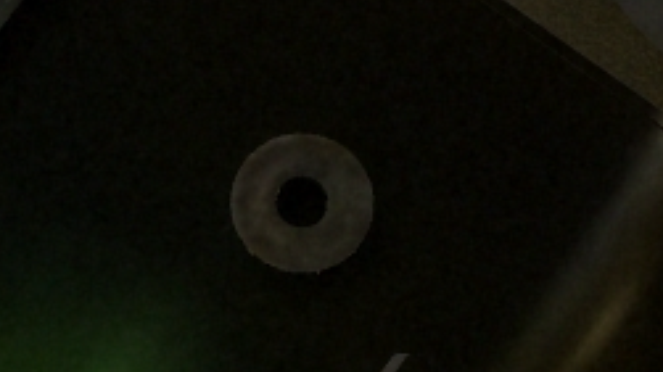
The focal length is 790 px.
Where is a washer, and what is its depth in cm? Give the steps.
Position in the image: (323, 151)
Endpoints: (230, 204), (372, 204)
Apparent span = 372 - 230 = 142 px
Physical span ≈ 1.9 cm
Distance = focal length * physical span / apparent span = 790 * 1.9 / 142 = 10.6 cm
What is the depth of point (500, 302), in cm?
10.4
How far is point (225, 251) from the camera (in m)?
0.107
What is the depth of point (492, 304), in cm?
10.4
